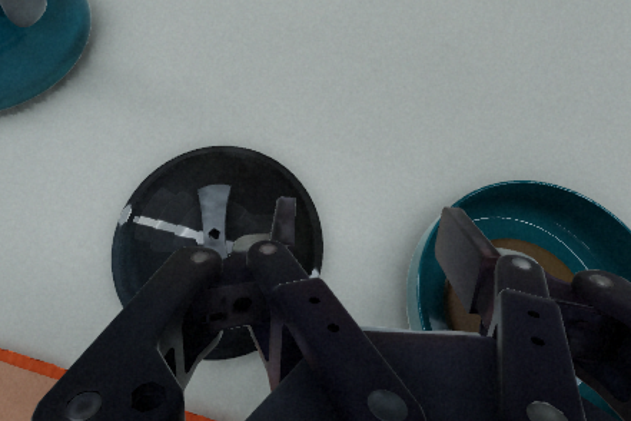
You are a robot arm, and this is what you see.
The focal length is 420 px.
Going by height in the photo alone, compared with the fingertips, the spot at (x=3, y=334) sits lower.
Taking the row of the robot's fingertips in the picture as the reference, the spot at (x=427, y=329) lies below it.
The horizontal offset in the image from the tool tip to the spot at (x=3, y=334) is 172 millimetres to the left.
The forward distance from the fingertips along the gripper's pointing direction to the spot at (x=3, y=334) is 11 millimetres.
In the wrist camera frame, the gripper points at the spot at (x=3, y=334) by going down.
